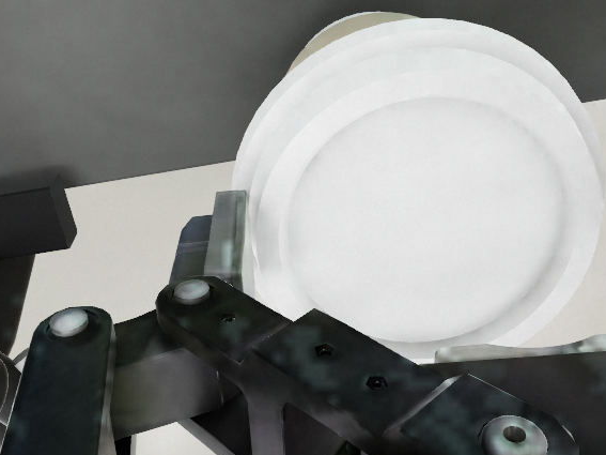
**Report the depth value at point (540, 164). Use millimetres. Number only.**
157

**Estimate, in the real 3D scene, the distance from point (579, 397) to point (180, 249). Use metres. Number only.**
0.08

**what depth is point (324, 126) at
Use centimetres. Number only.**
15

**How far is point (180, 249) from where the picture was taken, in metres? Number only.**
0.14

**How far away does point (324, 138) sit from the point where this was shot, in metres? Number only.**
0.15

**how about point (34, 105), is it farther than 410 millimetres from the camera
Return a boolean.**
False

